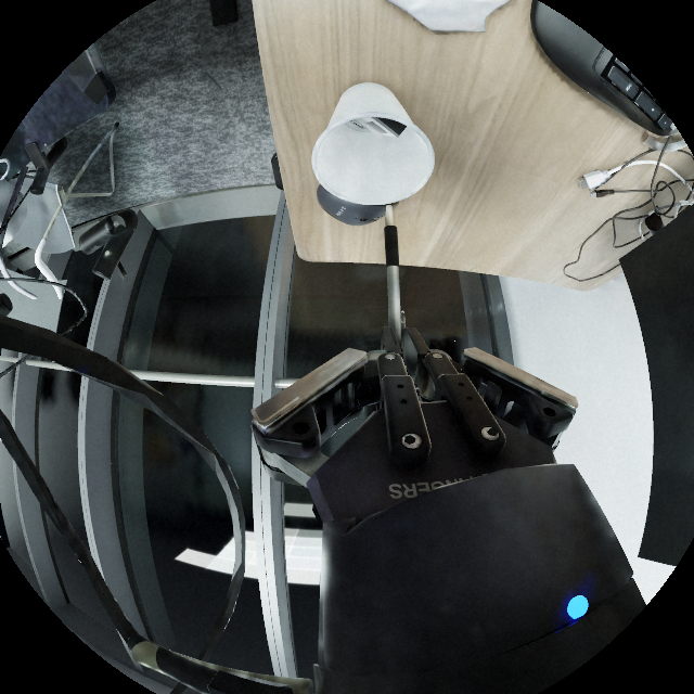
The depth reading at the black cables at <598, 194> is 22.4cm.
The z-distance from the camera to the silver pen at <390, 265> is 17.1cm.
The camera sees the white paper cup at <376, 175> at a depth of 20.9cm.
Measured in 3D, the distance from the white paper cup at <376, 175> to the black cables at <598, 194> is 33.5cm.
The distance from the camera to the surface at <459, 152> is 23.8cm.
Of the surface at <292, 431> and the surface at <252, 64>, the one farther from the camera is the surface at <252, 64>.
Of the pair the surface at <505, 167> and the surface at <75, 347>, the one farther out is the surface at <505, 167>.
